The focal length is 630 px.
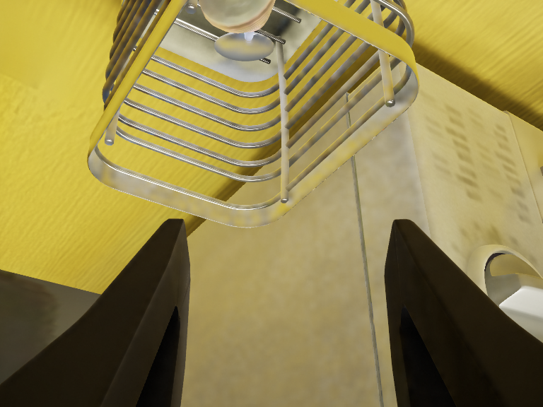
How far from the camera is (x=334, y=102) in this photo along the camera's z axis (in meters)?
0.23

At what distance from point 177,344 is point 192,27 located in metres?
0.20

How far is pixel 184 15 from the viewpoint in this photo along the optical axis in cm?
28.2

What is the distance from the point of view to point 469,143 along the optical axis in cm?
27.5

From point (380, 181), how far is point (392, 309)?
15.5 centimetres

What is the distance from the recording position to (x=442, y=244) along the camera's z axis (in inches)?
8.85

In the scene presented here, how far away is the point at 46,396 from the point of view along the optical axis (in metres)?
0.06

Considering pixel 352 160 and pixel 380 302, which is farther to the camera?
pixel 352 160

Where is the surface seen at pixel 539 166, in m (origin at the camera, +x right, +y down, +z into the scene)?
(0.131, -0.018, 0.307)

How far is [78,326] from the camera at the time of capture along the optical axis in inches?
2.88

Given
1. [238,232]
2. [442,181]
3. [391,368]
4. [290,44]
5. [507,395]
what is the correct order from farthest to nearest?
[238,232] → [290,44] → [442,181] → [391,368] → [507,395]

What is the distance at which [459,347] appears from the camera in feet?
0.24

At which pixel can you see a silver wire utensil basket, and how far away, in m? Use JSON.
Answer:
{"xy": [138, 19], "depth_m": 0.212}

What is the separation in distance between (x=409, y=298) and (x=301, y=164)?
226 millimetres

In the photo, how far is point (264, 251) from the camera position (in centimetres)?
32.0

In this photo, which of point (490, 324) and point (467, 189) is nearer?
point (490, 324)

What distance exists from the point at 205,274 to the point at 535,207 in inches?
7.34

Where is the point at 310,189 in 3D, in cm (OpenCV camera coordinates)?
(1.4, -0.5, 22.6)
